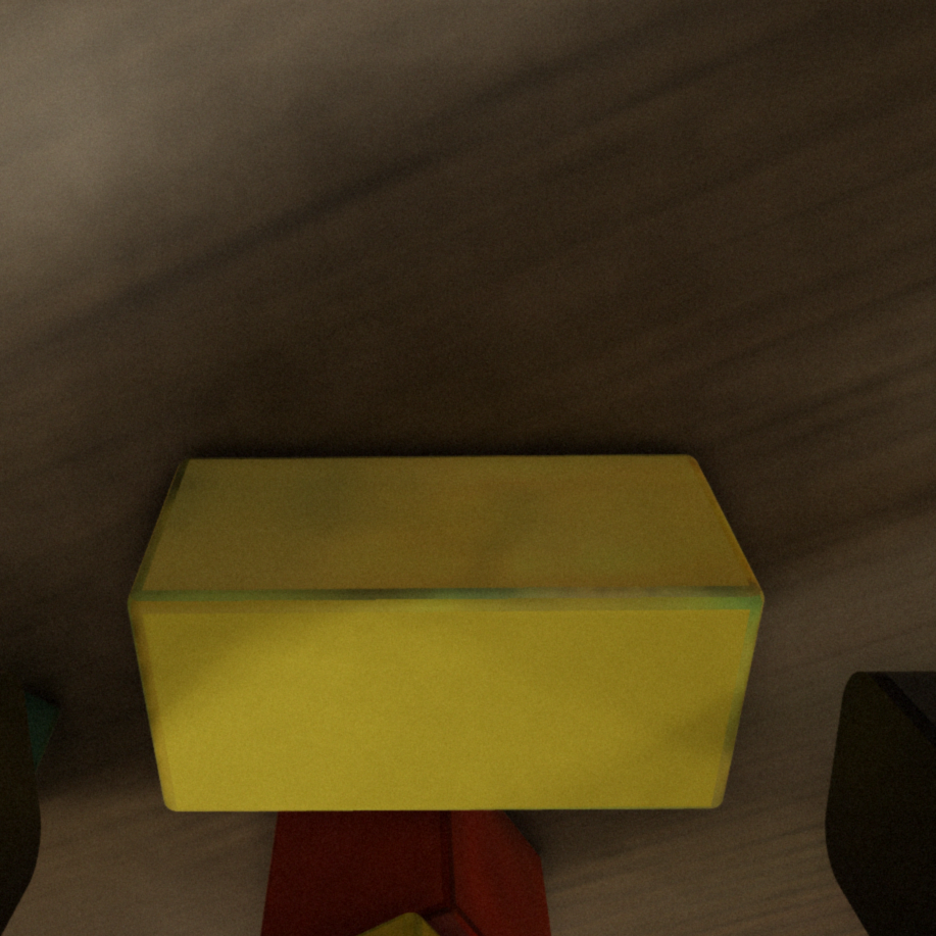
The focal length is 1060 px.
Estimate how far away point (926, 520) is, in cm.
13.0
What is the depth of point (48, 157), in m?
0.107
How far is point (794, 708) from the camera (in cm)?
14.6
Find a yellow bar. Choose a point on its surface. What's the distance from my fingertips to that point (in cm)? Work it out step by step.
Where the fingertips would meet: pixel (433, 742), depth ≈ 10.4 cm
Yellow bar: pixel (375, 690), depth ≈ 10.6 cm
Forward = object depth − fingertip depth = 10.6 − 10.4 = 0.2 cm
Right of the fingertips ≈ -0.6 cm
Down from the fingertips ≈ -0.5 cm
Distance = √(forward² + right² + down²) = √(0.2² + (-0.6)² + (-0.5)²) = 0.8 cm
